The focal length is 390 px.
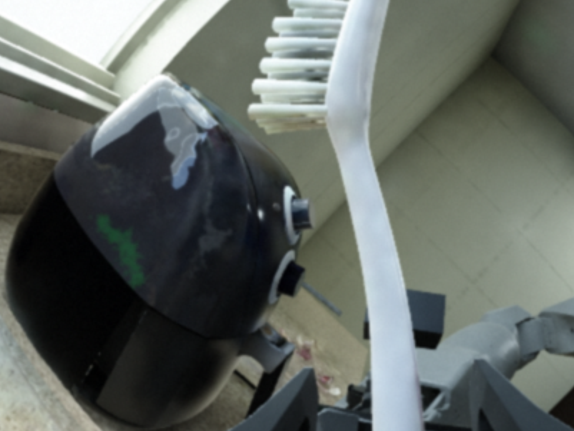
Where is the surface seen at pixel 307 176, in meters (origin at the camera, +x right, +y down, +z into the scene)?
(0.076, -0.150, 1.522)

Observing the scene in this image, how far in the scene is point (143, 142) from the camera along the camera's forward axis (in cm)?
30.5

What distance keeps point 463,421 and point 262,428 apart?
13.11 inches

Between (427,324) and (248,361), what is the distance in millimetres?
485

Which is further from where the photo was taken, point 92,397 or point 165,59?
point 165,59

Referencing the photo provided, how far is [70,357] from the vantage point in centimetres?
30.0

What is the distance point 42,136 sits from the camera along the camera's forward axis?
0.447 metres

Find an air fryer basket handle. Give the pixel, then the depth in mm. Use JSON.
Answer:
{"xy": [276, 355], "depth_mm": 373}

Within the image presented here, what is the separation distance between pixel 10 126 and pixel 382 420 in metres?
0.501

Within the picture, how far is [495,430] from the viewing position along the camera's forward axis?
6.7 centimetres

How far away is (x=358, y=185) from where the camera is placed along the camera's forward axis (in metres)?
0.101

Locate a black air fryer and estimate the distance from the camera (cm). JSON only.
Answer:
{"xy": [203, 208], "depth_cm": 29.2}

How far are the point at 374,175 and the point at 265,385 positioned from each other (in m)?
0.334

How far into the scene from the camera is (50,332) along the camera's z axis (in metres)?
0.305

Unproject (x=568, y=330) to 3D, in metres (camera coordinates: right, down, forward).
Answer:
(0.432, 0.168, 0.472)

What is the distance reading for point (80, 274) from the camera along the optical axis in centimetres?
29.7

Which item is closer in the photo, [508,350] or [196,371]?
[196,371]

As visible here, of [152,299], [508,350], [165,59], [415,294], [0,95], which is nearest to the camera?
[415,294]

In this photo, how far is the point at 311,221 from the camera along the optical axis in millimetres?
381
